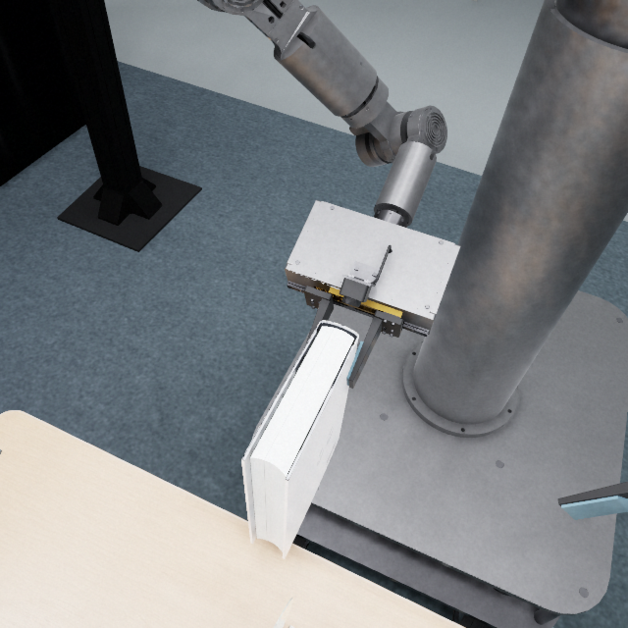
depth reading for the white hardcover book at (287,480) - 43.4 centimeters
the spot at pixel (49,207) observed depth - 177.5 centimeters
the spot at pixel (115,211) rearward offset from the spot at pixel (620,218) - 112.2 centimeters
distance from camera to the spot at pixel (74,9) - 130.4 centimeters
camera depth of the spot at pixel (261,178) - 192.0 centimeters
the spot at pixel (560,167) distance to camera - 54.2 centimeters
